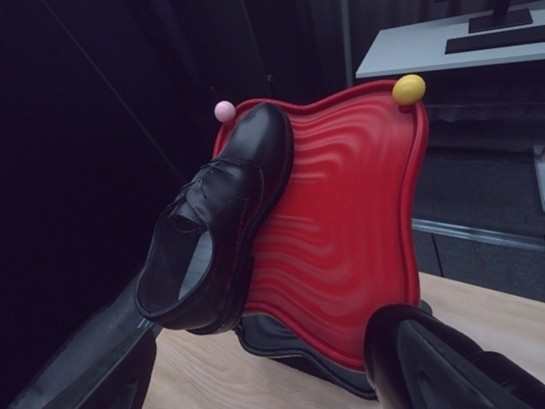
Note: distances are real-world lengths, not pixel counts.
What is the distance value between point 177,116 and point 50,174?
30.33 inches

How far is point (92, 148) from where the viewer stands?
1.328 metres

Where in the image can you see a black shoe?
(192, 282)

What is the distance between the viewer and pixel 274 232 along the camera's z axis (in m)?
0.297

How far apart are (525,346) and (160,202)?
1.762 m

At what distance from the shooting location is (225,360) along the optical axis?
1.786 feet

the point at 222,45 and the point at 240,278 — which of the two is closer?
the point at 240,278

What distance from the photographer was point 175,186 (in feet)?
5.514

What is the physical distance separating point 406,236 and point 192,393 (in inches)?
21.74

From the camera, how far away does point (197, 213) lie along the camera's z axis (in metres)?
0.211

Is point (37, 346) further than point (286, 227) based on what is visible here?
Yes

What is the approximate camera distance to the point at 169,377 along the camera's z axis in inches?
21.86

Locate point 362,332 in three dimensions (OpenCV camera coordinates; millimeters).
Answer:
(83, 119, 228)

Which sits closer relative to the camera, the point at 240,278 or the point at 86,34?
the point at 240,278

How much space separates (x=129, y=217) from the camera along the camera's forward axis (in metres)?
1.604

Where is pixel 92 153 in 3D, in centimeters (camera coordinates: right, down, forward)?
(-97.8, -27.5, 133.8)

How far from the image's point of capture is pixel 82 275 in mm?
1446

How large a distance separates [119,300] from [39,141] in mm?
1048
